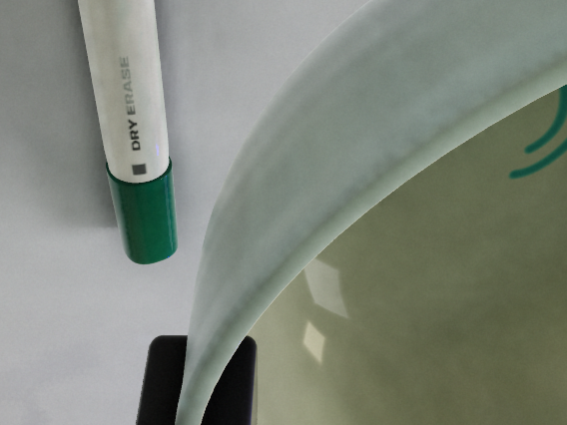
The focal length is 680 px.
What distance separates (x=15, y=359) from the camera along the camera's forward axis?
268 millimetres

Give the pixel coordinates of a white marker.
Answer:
[118, 72]

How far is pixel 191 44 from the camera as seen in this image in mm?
188

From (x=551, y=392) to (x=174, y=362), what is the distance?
0.394 feet

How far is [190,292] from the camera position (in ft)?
0.863

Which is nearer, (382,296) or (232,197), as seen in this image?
(232,197)

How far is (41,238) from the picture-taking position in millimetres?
226

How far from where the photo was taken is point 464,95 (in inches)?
2.60

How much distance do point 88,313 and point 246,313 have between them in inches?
7.70

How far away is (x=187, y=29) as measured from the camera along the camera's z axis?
0.184 metres

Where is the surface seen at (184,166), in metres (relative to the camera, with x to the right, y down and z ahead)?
(-0.032, -0.015, 0.218)

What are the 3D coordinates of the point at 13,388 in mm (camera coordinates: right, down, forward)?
(-111, 73, 281)

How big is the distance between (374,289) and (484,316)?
0.034m

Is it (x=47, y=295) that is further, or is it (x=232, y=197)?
(x=47, y=295)

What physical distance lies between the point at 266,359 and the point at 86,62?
9.4 cm

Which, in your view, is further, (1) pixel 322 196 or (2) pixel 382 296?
(2) pixel 382 296

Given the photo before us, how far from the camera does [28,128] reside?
0.195 m

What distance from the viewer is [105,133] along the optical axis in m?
0.186
